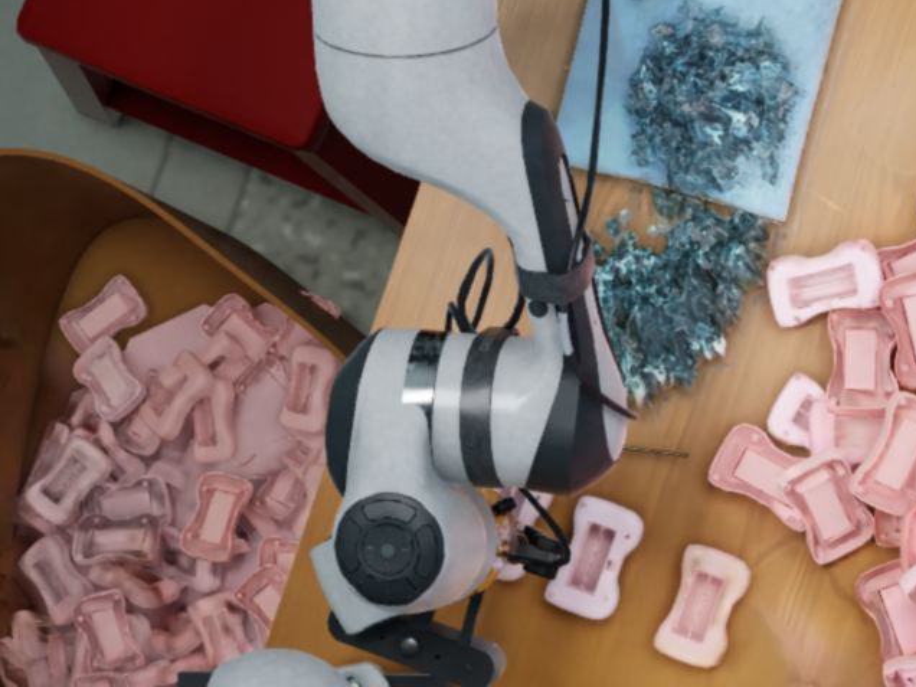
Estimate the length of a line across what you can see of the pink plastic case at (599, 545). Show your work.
Actual size ~ 8.5 cm
Opposite edges: (575, 613), (615, 504)
Apparent size = sqrt((615 - 575)**2 + (613 - 504)**2) = 116 px
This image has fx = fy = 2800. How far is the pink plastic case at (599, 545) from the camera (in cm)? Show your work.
Distance from the camera = focal length * actual size / apparent size = 2800 * 8.5 / 116 = 205.2 cm
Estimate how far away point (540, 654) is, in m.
2.084
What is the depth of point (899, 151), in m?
2.089
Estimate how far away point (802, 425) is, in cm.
207.4
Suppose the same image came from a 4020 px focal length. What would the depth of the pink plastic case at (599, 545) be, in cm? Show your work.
Distance from the camera = focal length * actual size / apparent size = 4020 * 8.5 / 116 = 294.6 cm
